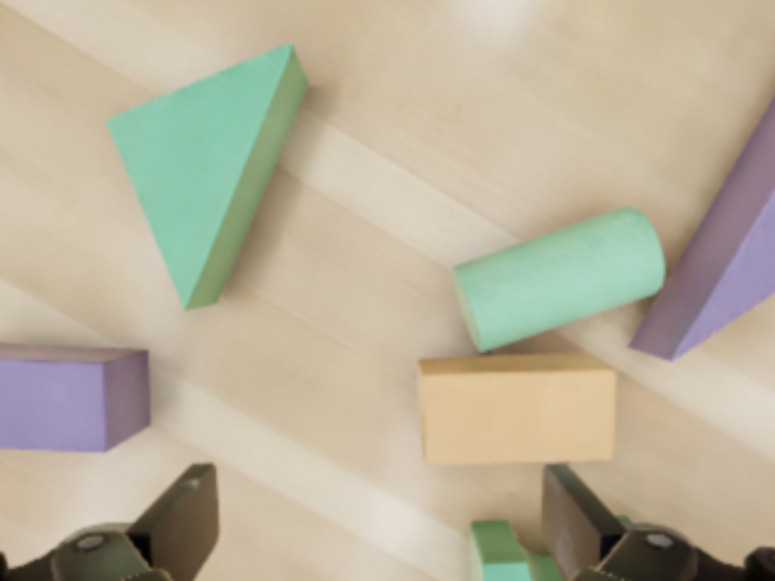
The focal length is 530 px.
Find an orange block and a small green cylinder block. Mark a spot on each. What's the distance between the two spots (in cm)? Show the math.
Orange block: at (572, 424), depth ≈ 20.7 cm
Small green cylinder block: at (542, 295), depth ≈ 19.9 cm
Difference across the image ≈ 5.1 cm
Depth difference = 20.7 − 19.9 = 0.8 cm
Total distance = √(difference across the image² + depth difference²) = √(5.1² + 0.8²) = 5.2 cm
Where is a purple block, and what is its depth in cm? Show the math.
Pixel: (95, 385)
Opposite edges: (27, 449), (32, 345)
Apparent size = √((32 − 27)² + (449 − 345)²) = 104 px
Actual size ≈ 4.4 cm
Depth = focal length × actual size / apparent size = 530 × 4.4 / 104 = 22.4 cm
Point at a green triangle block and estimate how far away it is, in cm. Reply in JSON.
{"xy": [185, 181], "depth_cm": 19.5}
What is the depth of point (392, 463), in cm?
25.1
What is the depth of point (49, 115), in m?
0.228
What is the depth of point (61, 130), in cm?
22.8
